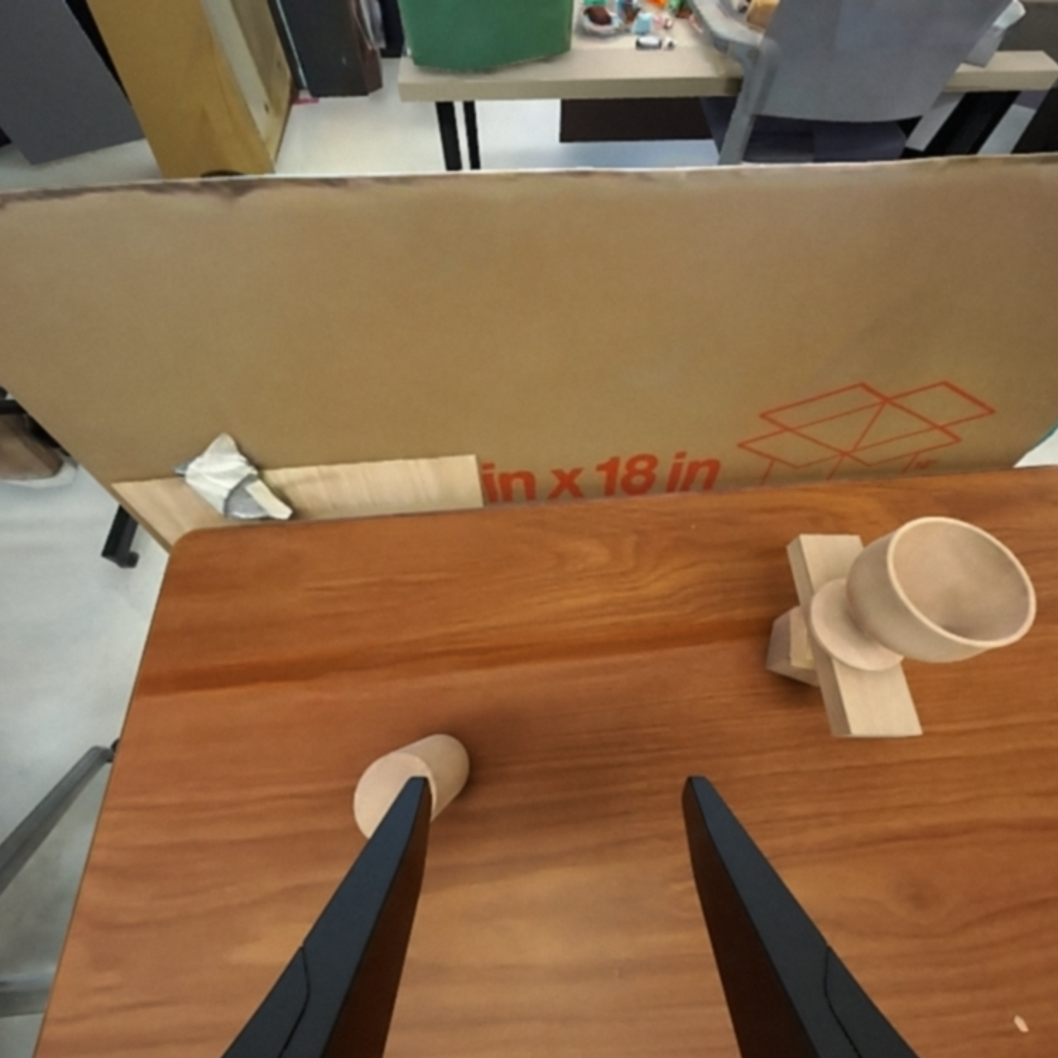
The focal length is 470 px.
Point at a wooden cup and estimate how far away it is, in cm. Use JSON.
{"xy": [934, 562], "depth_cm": 17.9}
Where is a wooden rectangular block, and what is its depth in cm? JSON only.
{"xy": [862, 701], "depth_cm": 19.3}
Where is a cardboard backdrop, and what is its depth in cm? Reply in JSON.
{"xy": [702, 298], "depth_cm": 22.6}
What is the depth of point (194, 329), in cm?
21.9
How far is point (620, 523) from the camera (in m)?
0.297
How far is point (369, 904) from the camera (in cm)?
8.1
